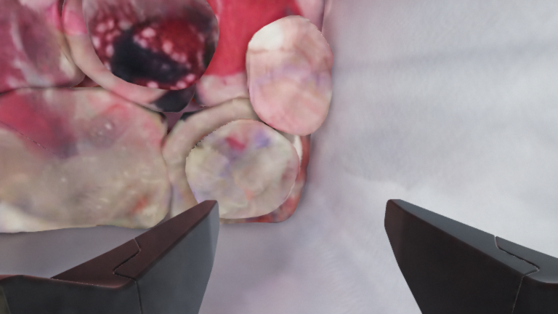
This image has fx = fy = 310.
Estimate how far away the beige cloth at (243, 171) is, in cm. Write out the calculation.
Physical span ≈ 11.6 cm
Endpoints: (198, 141), (285, 199)
Span in pixels = sqrt((285 - 198)^2 + (199 - 141)^2) = 105 px
Distance = focal length * physical span / span in pixels = 310 * 11.6 / 105 = 34.2 cm
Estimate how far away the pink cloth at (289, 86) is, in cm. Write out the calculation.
Physical span ≈ 11.8 cm
Endpoints: (289, 15), (289, 133)
Span in pixels = 133 - 15 = 118 px
Distance = focal length * physical span / span in pixels = 310 * 11.8 / 118 = 31.0 cm
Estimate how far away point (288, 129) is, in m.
0.338
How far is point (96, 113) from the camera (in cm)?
30.9
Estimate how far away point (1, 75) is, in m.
0.282
